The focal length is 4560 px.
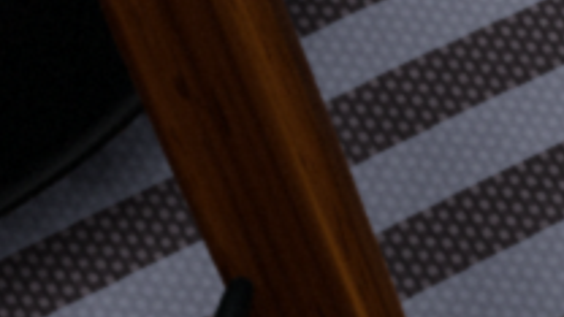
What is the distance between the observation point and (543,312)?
25.61 inches

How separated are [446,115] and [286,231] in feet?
0.58

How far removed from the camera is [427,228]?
0.66 metres

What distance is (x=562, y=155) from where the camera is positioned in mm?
663

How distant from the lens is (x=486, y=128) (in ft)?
2.18

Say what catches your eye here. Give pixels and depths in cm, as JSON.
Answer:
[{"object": "utensil", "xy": [229, 17], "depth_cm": 48.4}]

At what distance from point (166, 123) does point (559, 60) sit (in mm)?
188

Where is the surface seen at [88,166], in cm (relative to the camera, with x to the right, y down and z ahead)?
(-2.8, 0.1, 66.2)

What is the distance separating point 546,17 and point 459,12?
0.01 m

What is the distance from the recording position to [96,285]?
0.65 metres

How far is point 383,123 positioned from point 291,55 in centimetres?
17.9

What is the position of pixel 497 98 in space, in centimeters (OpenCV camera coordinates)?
(3.2, -0.9, 66.8)

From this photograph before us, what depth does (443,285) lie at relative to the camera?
65.3 centimetres

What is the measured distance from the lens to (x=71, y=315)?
0.65 meters

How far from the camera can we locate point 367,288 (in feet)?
1.62
